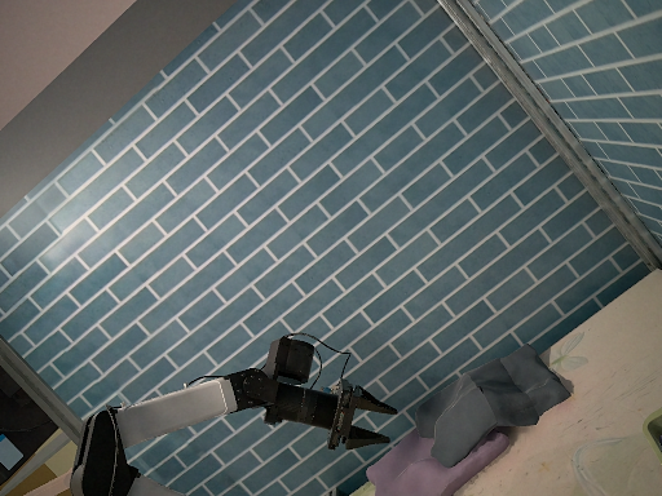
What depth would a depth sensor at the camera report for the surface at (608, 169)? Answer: ~1089 millimetres
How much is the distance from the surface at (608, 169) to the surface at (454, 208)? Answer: ~258 millimetres
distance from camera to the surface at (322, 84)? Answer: ~1145 millimetres
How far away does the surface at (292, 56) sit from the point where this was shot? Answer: ~1138 millimetres
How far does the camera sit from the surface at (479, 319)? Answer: ~1209 millimetres
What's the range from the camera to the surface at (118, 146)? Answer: ~1178 millimetres
